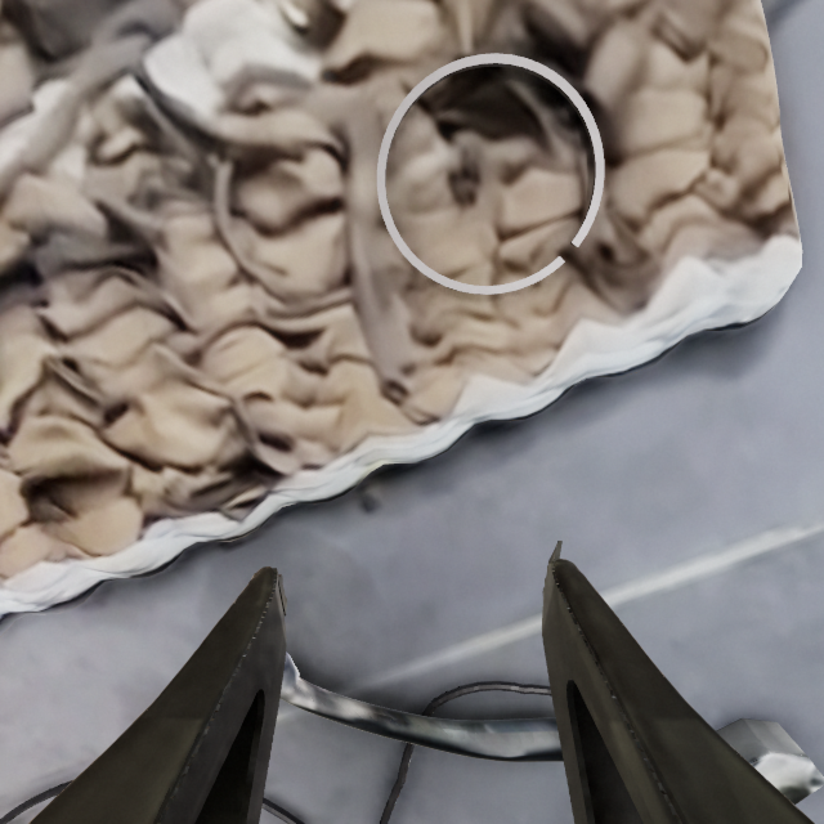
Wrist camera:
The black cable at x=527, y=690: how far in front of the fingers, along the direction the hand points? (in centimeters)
4.1 centimeters
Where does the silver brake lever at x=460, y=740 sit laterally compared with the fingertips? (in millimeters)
17 millimeters right
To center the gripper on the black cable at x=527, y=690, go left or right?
Right
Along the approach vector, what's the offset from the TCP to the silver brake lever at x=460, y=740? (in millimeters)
26 millimeters
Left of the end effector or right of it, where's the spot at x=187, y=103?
Left
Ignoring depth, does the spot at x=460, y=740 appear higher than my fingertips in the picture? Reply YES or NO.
NO
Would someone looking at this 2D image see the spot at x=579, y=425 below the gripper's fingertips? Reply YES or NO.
NO
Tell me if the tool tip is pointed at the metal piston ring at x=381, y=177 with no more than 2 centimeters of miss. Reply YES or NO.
NO
